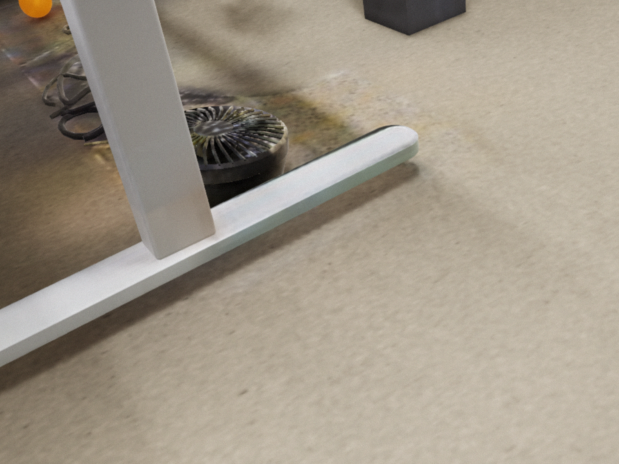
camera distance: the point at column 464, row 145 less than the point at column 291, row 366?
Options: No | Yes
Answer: No
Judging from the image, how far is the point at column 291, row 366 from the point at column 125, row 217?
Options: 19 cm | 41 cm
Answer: 41 cm
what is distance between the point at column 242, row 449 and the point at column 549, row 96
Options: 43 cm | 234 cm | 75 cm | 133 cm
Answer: 75 cm
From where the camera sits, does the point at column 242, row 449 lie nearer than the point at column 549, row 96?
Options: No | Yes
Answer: Yes
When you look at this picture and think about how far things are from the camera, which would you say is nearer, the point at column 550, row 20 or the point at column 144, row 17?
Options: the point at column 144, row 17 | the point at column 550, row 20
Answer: the point at column 144, row 17
